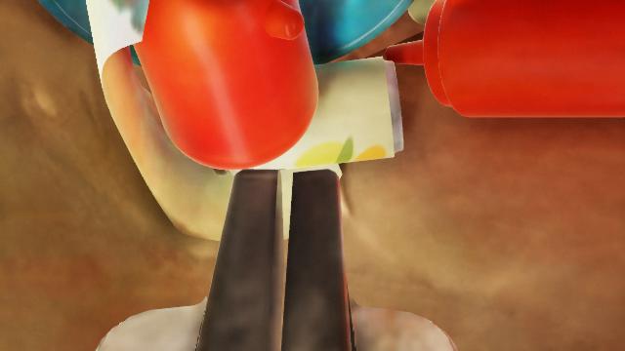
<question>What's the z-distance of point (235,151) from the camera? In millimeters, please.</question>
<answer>The depth is 149 mm.</answer>
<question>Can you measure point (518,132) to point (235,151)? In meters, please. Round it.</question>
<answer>Close to 0.08 m.</answer>
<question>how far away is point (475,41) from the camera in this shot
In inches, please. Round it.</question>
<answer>The depth is 6 in.</answer>
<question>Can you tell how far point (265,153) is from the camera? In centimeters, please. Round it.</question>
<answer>Its depth is about 15 cm.</answer>
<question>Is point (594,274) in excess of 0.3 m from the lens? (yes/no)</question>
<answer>No</answer>
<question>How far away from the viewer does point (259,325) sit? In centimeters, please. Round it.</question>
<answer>Approximately 7 cm.</answer>
